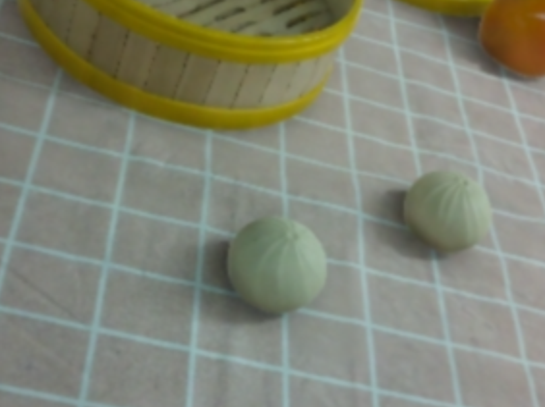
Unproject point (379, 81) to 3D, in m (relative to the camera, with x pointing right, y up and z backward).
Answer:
(0.077, 0.088, -0.614)

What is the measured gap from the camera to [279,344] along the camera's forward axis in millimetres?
420

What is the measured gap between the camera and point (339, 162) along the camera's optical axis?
534 mm

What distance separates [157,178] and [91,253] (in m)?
0.068

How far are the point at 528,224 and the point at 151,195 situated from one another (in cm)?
25.6

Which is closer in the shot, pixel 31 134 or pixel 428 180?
pixel 31 134

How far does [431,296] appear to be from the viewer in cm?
48.2

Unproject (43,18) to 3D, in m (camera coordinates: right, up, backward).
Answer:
(-0.138, 0.112, -0.498)

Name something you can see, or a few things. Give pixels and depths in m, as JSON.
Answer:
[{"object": "orange toy pear", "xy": [544, 8], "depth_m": 0.650}, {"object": "white bun", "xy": [447, 211], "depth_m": 0.489}]

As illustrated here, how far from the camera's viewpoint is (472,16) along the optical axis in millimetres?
732

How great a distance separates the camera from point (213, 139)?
50.6 centimetres

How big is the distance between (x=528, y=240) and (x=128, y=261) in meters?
0.269

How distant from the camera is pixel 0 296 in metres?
0.380

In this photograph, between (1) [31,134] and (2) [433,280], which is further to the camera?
(2) [433,280]

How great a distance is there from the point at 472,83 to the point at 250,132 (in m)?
0.219

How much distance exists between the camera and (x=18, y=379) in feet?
1.165

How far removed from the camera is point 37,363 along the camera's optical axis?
1.192 feet

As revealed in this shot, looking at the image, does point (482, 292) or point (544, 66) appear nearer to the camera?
point (482, 292)
